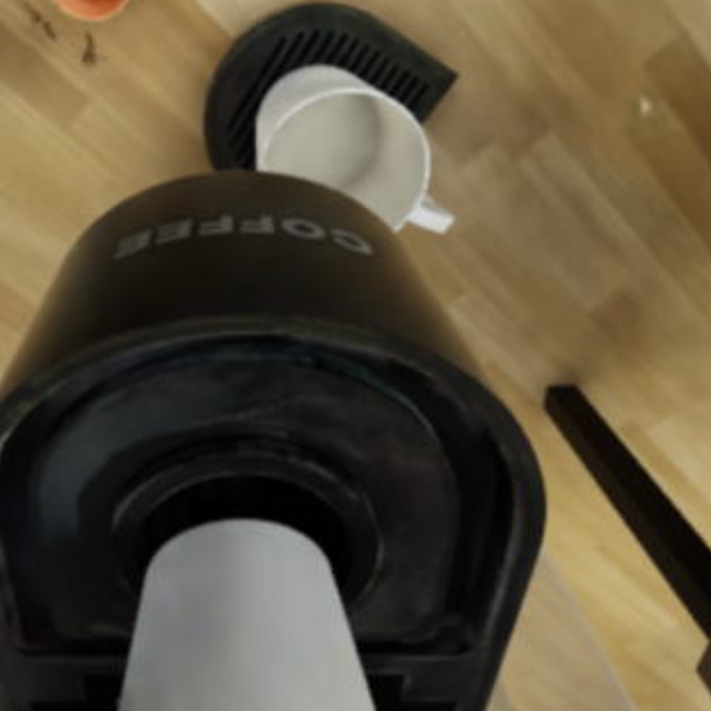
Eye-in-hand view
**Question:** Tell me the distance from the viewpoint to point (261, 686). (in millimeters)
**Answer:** 89 millimeters

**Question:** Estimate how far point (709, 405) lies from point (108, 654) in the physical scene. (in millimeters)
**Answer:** 500 millimeters

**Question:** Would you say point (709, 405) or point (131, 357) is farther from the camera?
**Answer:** point (709, 405)

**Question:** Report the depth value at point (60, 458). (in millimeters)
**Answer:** 112 millimeters

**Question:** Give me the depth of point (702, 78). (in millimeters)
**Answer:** 382 millimeters

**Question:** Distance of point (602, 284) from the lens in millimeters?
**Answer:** 453 millimeters

